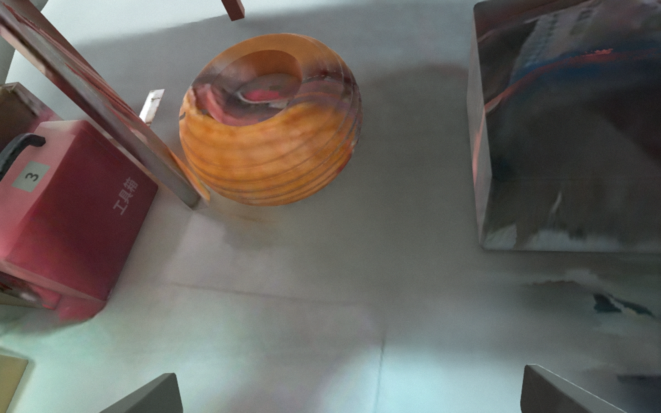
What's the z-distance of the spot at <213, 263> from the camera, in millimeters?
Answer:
760 mm.
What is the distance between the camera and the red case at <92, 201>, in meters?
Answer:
0.714 m.
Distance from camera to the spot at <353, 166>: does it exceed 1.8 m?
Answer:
Nope.
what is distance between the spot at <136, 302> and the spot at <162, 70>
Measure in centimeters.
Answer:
59.6 cm.
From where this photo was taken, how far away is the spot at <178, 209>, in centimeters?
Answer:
83.8 cm.
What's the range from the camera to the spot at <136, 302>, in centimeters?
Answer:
75.9 cm.
